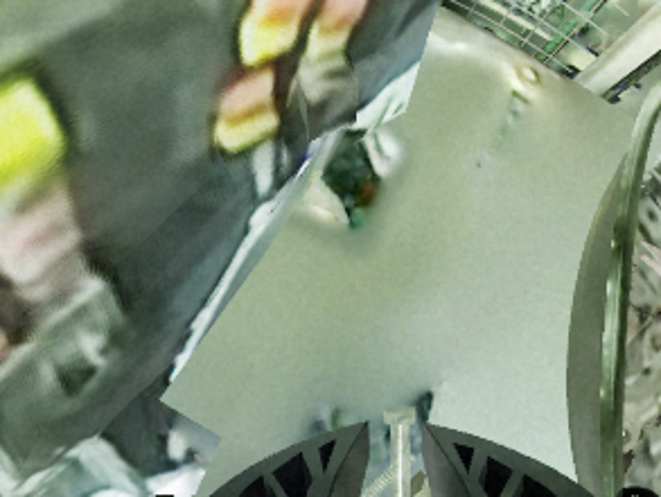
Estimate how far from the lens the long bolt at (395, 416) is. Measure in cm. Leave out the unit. 11.2
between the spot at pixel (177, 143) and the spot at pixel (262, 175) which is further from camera spot at pixel (262, 175)
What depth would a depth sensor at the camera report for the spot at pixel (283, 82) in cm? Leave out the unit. 7.5
